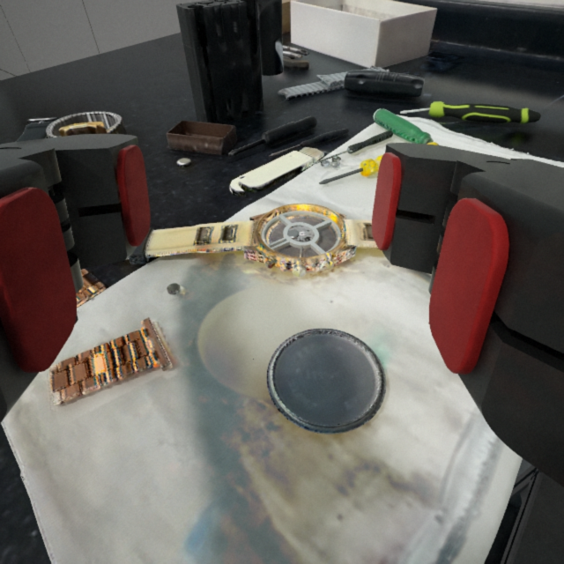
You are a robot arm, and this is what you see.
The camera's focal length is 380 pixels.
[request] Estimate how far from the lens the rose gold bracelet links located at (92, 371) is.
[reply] Roughly 16.0 centimeters from the viewpoint.
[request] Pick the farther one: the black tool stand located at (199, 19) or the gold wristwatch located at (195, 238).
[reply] The black tool stand.
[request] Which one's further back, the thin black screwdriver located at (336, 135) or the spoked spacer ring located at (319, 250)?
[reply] Looks like the thin black screwdriver.
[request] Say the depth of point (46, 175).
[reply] The depth is 9.9 centimeters.
